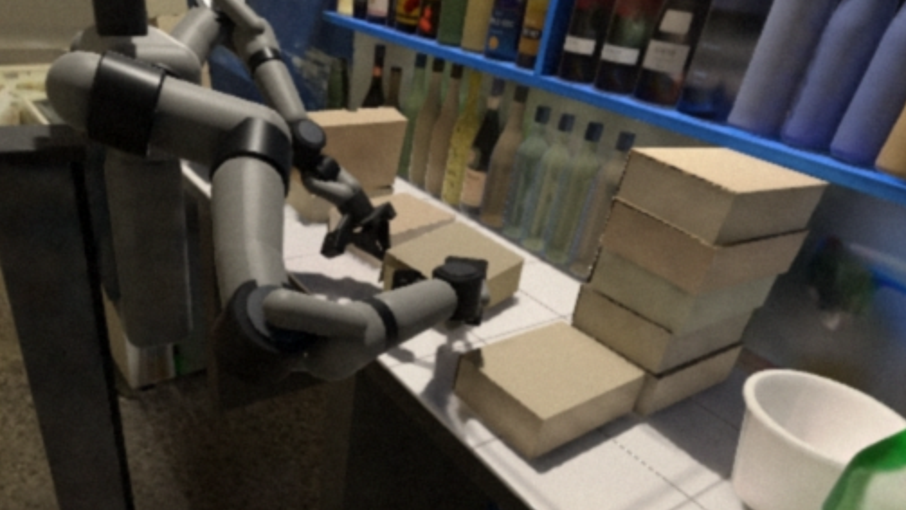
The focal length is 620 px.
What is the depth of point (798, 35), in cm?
85.3
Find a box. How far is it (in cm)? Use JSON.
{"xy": [629, 336], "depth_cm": 89.8}
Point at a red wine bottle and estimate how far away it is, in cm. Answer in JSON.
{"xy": [672, 69], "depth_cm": 102.1}
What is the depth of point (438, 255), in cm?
110.6
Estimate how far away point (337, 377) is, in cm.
61.5
